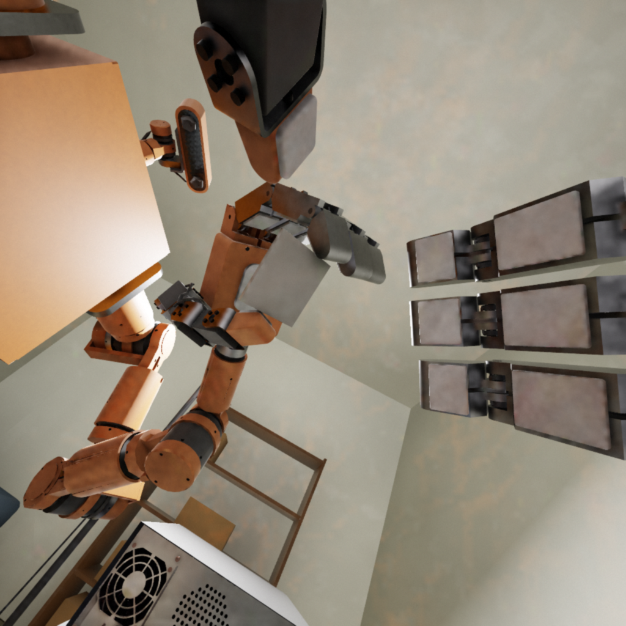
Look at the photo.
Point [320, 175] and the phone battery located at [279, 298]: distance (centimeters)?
157.7 cm

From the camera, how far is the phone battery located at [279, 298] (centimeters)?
22.8 cm

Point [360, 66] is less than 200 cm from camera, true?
Yes

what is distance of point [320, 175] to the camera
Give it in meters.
1.596 m

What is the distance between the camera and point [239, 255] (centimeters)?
30.8 cm

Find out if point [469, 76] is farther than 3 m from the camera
No

